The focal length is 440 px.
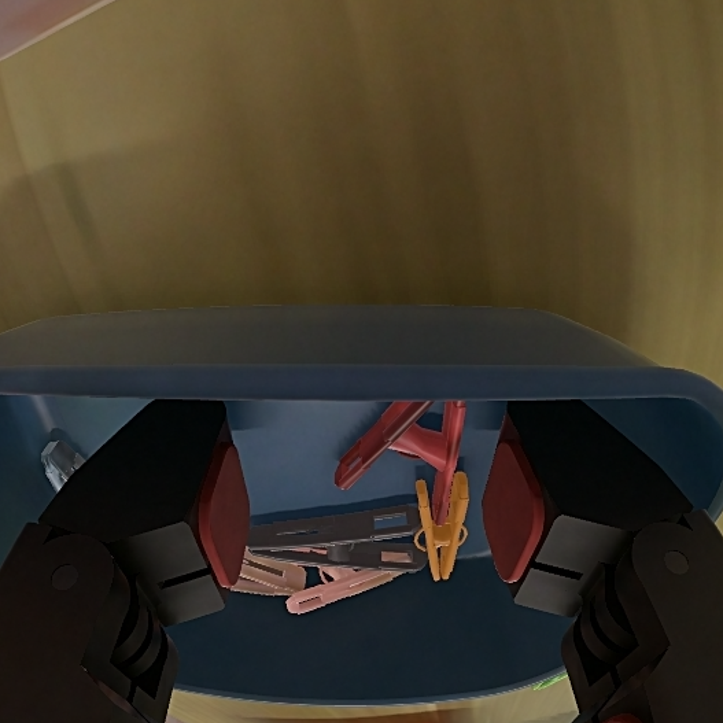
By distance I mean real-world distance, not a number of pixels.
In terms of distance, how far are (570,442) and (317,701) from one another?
149 millimetres

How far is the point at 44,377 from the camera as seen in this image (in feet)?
0.197

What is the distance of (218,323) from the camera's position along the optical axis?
97 mm

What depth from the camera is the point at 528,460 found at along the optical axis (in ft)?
0.314

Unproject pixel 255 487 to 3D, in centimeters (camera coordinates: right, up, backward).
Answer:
(-4.1, -4.9, -16.4)

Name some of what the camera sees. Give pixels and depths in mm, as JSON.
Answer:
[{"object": "dark gray clothespin", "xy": [343, 534], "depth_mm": 161}, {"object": "yellow-orange clothespin", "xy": [449, 530], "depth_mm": 164}, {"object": "red clothespin", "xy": [442, 452], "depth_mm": 138}]

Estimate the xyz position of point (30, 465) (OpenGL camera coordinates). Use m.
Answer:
(-0.134, -0.043, -0.141)

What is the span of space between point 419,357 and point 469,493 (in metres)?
0.112

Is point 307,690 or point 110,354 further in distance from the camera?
point 307,690

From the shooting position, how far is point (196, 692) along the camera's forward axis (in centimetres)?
14.5

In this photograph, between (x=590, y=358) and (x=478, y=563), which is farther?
(x=478, y=563)

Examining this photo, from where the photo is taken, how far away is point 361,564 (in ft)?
0.556

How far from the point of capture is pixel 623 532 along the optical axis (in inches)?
2.95

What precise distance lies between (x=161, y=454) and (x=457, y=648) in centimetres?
15.5

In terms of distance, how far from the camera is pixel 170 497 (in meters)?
0.083

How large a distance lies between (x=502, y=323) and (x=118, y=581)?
9.8 cm

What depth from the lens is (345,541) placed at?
6.25 inches
